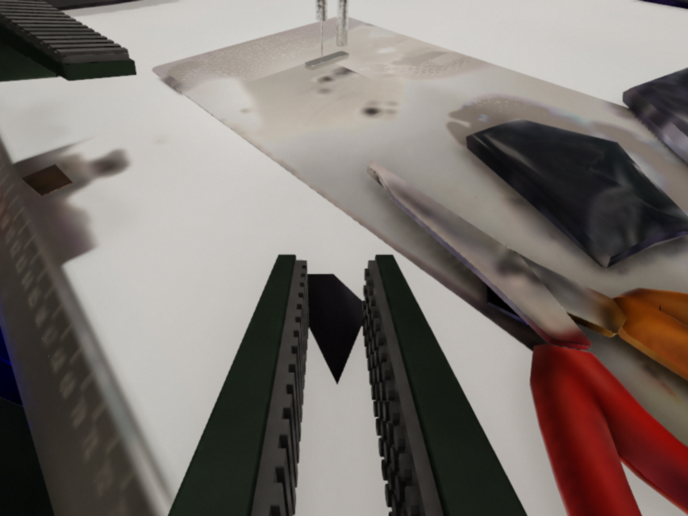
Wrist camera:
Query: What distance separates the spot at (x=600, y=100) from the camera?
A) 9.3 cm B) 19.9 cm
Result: B) 19.9 cm
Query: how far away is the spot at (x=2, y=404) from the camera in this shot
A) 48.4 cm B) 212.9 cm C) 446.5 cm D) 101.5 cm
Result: A) 48.4 cm
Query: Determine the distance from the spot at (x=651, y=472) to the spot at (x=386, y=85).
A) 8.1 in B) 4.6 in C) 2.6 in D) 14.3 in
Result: A) 8.1 in
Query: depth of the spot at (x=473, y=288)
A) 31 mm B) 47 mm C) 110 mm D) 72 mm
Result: C) 110 mm
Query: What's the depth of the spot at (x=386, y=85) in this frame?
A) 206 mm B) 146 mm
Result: A) 206 mm
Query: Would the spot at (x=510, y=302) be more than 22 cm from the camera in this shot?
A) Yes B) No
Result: B) No
